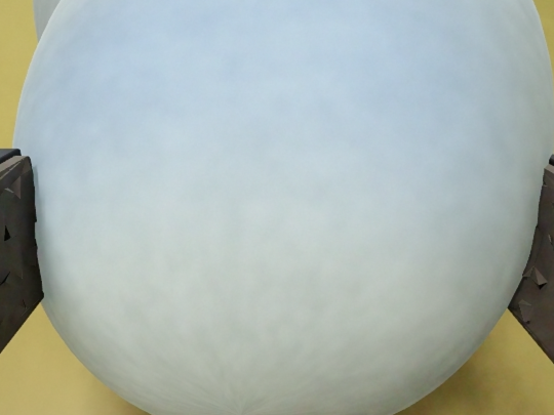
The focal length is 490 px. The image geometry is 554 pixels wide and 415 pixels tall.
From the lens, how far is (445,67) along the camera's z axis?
0.066 metres

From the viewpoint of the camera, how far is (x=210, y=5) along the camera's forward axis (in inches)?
2.69

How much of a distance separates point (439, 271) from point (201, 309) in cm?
3.1

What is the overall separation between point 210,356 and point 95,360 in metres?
0.025

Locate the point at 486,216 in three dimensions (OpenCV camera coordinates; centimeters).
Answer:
(2.7, 0.1, 6.6)

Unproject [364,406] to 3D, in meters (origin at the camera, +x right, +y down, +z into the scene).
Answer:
(0.013, 0.030, 0.073)

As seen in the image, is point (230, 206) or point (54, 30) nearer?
point (230, 206)

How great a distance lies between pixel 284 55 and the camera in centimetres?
6.4

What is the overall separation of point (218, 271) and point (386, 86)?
0.032 meters

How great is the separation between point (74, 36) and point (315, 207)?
51 millimetres

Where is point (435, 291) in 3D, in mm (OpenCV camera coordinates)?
(20, 11, 65)

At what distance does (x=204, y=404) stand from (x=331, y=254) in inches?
1.33

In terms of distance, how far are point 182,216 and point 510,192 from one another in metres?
0.044

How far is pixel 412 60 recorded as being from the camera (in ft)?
0.212

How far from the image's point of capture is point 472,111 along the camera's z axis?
66mm

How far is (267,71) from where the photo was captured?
6.3cm

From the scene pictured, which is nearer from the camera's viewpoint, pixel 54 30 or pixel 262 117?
pixel 262 117

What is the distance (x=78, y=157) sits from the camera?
0.233 feet

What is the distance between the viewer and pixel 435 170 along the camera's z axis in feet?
0.206

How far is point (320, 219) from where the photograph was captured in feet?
0.199

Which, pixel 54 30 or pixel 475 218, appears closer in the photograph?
pixel 475 218
